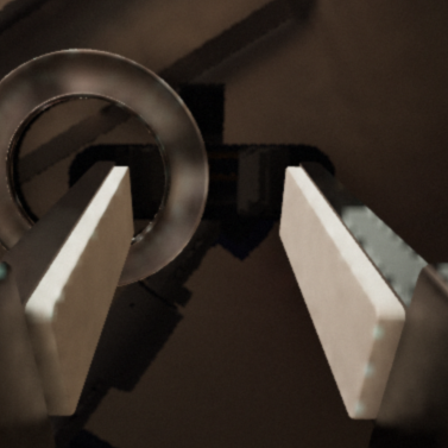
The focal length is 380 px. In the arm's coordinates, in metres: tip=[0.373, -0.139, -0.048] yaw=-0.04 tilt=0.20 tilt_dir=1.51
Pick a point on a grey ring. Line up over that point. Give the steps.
Grey ring: pixel (54, 86)
Where the gripper would land: (205, 187)
Error right in the picture ≈ -0.039 m
Error up in the picture ≈ 0.026 m
Picture right, in the arm's axes = (cos(yaw), sin(yaw)) = (cos(-0.04), sin(-0.04)) = (0.999, -0.040)
Picture up, in the arm's axes = (-sin(yaw), cos(yaw)) = (0.040, 0.999)
Move = error right · picture right + error up · picture up = -0.039 · (0.999, -0.040) + 0.026 · (0.040, 0.999) = (-0.038, 0.028) m
Target = tip + move = (0.373, -0.139) + (-0.038, 0.028) = (0.335, -0.111) m
Length of the move = √((-0.038)² + 0.028²) = 0.047 m
Lined up before moving (within 0.02 m)? 0.047 ≥ 0.02, so no
